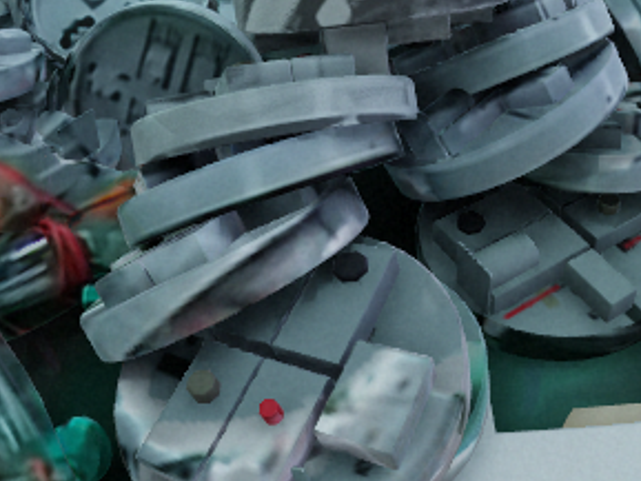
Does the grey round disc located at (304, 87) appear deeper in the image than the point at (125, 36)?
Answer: No
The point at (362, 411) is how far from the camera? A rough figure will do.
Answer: 17 cm
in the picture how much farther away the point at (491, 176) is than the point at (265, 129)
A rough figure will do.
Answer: 3 cm
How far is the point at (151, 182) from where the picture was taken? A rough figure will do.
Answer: 22 cm
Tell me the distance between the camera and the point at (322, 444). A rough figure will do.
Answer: 17 cm
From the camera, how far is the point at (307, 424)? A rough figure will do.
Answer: 17 cm
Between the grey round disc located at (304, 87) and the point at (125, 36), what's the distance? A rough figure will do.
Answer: 15 cm
